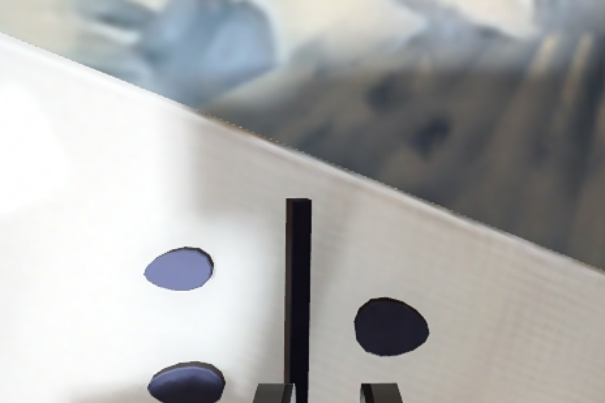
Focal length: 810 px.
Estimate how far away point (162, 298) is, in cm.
17.0
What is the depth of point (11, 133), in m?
0.163
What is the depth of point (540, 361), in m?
0.177
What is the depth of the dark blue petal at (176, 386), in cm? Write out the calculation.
Physical span ≈ 1.6 cm
Edge pixels: (147, 386), (224, 386)
Span in the image = 224 - 147 = 77 px
Depth = focal length · physical span / span in the image = 810 · 1.6 / 77 = 16.8 cm
